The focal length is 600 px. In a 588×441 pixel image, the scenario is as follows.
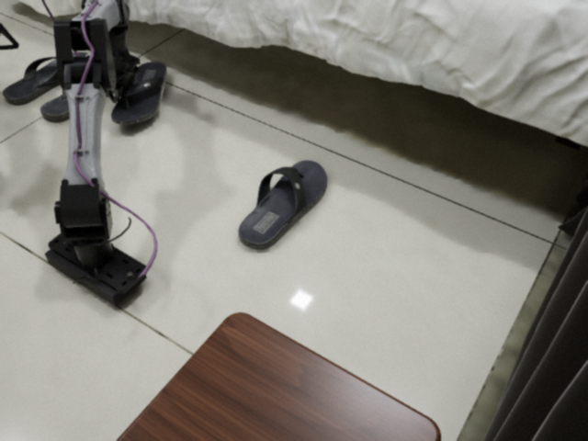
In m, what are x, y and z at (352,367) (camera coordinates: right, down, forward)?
(0.099, 0.249, 1.015)

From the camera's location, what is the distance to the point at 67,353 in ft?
3.384

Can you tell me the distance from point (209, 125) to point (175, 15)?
0.269 metres

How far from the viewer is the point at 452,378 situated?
100.2cm

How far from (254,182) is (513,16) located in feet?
2.036

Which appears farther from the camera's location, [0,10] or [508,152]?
[0,10]

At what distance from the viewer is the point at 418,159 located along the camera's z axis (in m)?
1.397

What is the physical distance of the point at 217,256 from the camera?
1.185 metres

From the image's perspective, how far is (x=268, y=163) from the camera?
1.385 metres

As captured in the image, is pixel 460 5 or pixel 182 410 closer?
pixel 182 410

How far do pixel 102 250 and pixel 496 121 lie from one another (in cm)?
99.6

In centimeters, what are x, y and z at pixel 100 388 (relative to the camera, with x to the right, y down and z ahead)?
(-31.8, 27.5, 98.6)

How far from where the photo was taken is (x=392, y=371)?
1.011 m

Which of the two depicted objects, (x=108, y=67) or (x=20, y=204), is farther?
(x=20, y=204)

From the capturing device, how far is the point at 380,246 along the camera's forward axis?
3.960 ft

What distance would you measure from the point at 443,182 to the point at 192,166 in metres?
0.568

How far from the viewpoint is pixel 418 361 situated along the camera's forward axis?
102.5 cm
